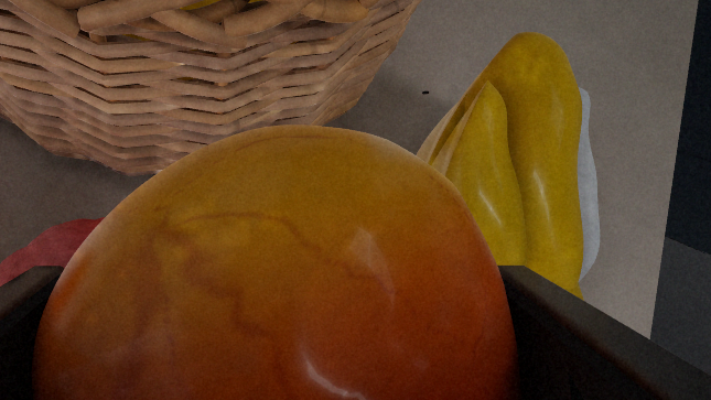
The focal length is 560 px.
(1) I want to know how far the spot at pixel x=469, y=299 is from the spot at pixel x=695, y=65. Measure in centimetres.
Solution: 164.1 centimetres
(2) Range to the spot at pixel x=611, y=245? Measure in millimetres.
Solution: 240 millimetres
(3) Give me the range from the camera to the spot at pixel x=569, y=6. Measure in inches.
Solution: 11.3 inches
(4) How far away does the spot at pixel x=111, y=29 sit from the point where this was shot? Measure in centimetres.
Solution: 11.0 centimetres
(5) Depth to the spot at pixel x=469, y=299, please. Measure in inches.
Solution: 2.1 inches
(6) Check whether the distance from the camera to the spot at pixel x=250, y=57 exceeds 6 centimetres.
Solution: Yes
